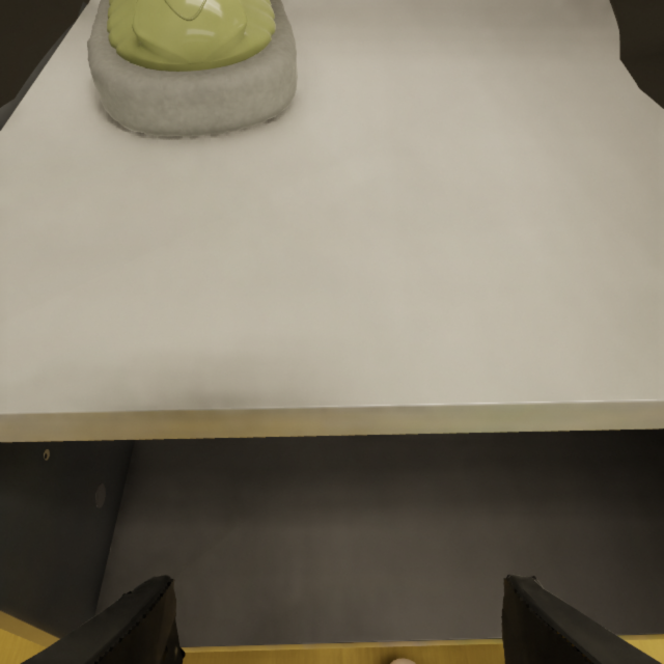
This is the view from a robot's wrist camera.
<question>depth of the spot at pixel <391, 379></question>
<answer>~13.0 cm.</answer>
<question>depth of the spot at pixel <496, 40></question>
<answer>~25.1 cm.</answer>
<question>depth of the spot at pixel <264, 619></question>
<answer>~27.4 cm.</answer>
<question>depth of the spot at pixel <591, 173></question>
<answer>~18.4 cm.</answer>
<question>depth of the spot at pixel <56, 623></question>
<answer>~23.7 cm.</answer>
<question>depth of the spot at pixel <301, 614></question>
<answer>~27.6 cm.</answer>
